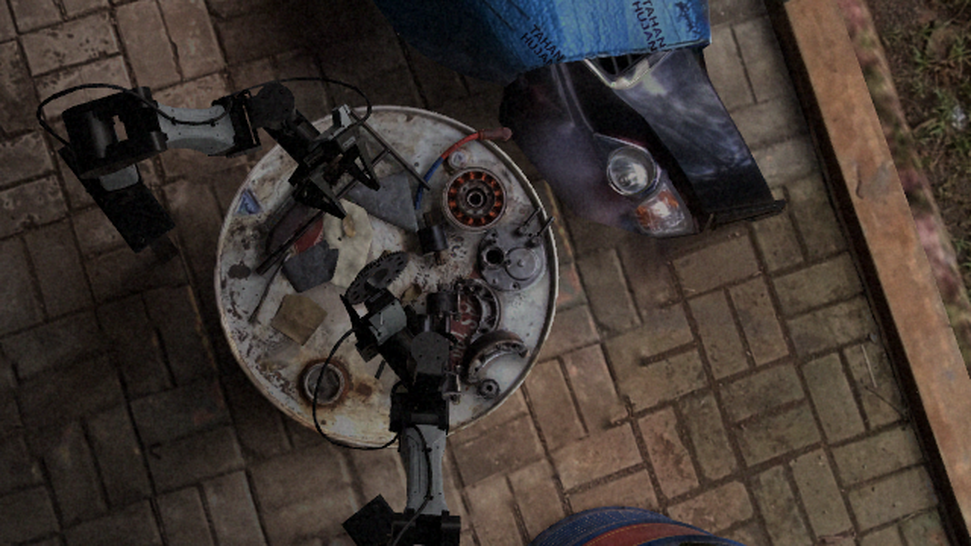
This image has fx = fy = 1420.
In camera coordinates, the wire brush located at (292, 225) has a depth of 2.33 metres.
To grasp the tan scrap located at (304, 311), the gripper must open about 0.07 metres.
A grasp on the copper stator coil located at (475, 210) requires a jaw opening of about 0.11 metres.
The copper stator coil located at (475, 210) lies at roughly 2.36 metres from the camera.
